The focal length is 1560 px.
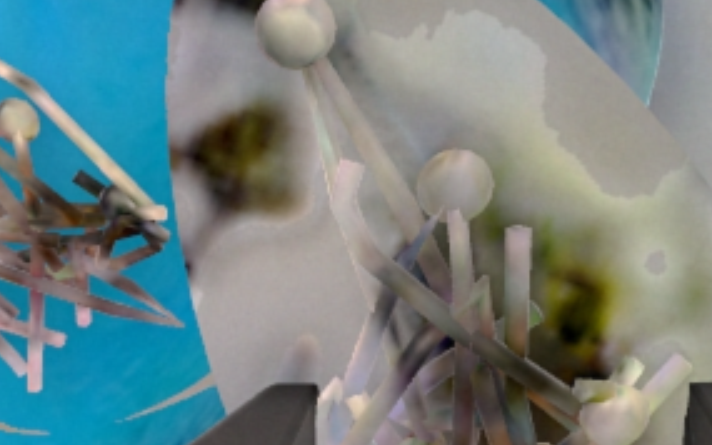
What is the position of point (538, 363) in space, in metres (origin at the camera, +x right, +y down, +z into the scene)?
(0.010, 0.008, 0.087)

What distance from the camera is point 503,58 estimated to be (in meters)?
0.08

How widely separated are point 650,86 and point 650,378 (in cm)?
5.0

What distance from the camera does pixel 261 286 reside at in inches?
3.39

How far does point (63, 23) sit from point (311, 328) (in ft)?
0.18

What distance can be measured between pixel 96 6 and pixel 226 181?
0.05 meters

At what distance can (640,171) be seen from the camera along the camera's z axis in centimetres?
8.2

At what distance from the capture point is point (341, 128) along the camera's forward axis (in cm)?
8.1

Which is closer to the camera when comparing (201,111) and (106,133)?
(201,111)

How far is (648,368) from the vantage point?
0.09m

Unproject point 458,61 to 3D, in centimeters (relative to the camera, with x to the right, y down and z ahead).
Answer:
(0.5, -0.8, 7.9)

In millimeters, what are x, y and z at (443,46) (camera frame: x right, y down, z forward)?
(4, -9, 79)

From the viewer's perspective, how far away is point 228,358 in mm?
89

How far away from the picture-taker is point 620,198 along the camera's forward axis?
3.24 inches

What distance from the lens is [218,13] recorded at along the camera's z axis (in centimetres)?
7.9

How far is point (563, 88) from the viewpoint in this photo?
0.261 feet

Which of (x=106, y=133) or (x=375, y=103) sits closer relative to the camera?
(x=375, y=103)

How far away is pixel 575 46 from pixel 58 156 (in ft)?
0.23

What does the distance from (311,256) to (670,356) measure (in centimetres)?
2.1
